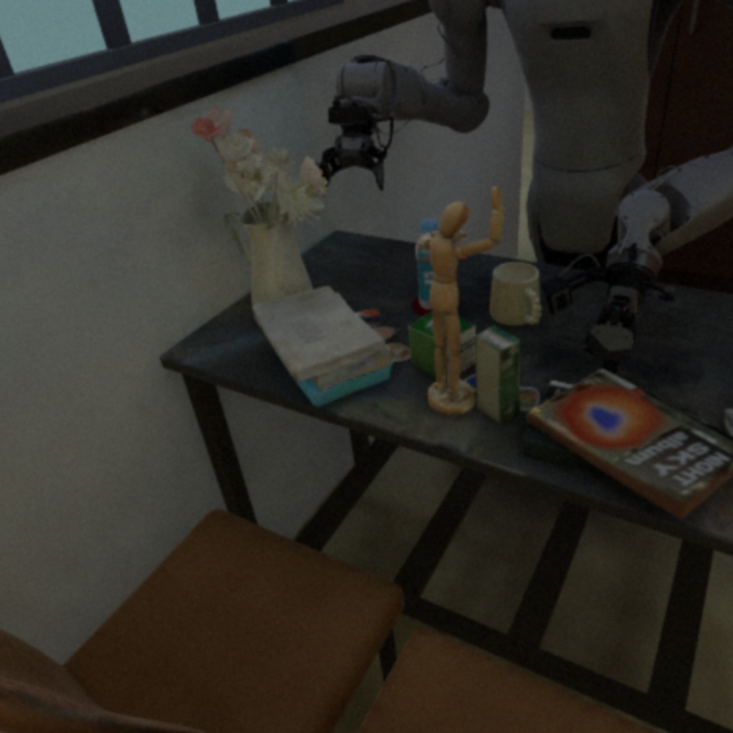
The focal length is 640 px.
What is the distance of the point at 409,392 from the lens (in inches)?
40.31

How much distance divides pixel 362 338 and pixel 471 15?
2.291ft

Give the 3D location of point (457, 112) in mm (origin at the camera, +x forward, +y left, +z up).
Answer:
(1444, -207, 574)

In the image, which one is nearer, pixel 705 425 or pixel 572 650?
pixel 705 425

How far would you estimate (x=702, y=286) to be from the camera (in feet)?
8.469

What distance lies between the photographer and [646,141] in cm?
237.4

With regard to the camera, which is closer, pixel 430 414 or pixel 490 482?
pixel 430 414

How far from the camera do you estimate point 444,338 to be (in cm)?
92.8

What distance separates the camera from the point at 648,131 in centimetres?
235.4

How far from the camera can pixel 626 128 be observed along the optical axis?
3.998ft

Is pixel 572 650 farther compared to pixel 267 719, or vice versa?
pixel 572 650

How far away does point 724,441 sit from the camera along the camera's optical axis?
80.1cm

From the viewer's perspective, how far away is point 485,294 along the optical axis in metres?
1.252

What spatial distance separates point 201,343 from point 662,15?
38.85 inches

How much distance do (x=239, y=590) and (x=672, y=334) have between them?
86.6 centimetres

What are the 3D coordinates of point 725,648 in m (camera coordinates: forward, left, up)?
(1.384, -0.792, -0.620)

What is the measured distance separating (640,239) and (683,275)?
1.875 meters
